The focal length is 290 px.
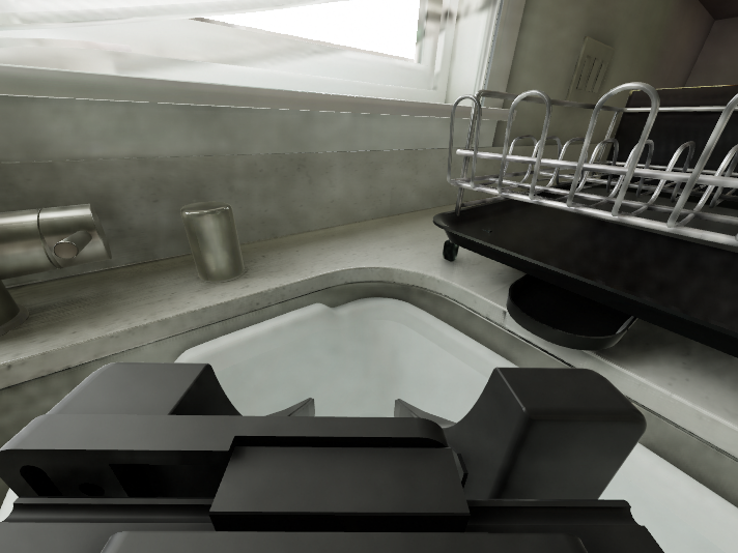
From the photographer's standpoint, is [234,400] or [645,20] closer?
[234,400]

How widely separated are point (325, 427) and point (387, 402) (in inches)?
13.96

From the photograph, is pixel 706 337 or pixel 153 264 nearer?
pixel 706 337

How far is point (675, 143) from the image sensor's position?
0.429 meters

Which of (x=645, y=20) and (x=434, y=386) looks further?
(x=645, y=20)

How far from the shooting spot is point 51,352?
0.605 feet

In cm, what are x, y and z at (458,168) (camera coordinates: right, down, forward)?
(16.7, -20.5, 54.6)

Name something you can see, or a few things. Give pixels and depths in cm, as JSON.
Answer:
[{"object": "metal dish rack", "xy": [572, 207], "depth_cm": 20.2}, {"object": "metal air gap cap", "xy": [222, 240], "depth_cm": 25.8}, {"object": "silver tap handle", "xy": [79, 224], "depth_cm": 19.9}]

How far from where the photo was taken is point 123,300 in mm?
237

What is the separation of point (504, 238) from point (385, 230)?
18.6cm

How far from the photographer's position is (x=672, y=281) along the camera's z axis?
20.7 cm

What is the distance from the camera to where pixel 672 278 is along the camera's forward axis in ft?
0.694

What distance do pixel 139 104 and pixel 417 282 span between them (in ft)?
1.024

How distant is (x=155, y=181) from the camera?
0.280 metres

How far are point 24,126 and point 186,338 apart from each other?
0.685ft

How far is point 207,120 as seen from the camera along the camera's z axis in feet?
0.943

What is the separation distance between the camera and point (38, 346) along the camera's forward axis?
0.186 metres

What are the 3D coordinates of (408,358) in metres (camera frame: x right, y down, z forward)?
(0.043, 0.091, 0.321)
